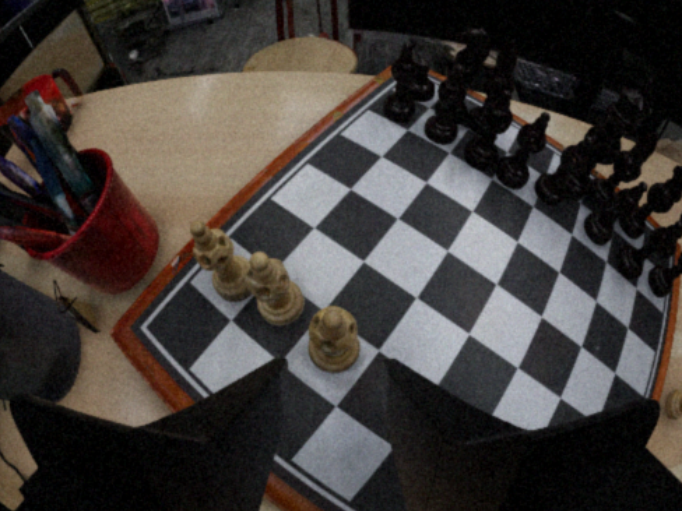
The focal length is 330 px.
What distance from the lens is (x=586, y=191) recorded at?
217 mm

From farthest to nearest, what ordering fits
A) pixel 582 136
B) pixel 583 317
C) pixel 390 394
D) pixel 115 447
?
1. pixel 582 136
2. pixel 583 317
3. pixel 390 394
4. pixel 115 447

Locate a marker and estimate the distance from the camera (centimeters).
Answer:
(88, 197), 18.0 centimeters

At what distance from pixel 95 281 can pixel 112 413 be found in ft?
0.315

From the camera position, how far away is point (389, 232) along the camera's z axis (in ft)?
0.697

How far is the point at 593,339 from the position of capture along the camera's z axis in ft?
0.582

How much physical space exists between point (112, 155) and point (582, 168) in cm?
42.5

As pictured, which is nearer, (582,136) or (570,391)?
(570,391)

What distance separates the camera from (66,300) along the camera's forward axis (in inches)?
7.16

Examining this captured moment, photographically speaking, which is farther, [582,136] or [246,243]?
[582,136]

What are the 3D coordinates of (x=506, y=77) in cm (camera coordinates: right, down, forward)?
(12.6, -13.6, 20.2)

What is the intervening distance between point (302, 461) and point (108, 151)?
34.8cm

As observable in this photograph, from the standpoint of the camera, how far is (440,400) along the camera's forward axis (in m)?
0.066

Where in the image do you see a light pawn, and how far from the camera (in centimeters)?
[333, 358], 16.4 centimeters

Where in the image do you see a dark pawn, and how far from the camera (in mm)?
[665,279], 177 mm

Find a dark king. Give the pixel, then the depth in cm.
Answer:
(624, 120), 15.0 cm

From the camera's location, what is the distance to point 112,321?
0.204 metres

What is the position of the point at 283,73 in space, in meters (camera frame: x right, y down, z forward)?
(-0.064, -0.203, 0.323)

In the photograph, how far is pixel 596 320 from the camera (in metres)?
0.183

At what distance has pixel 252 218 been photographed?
0.709 ft

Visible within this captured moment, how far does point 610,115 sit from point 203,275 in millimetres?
299
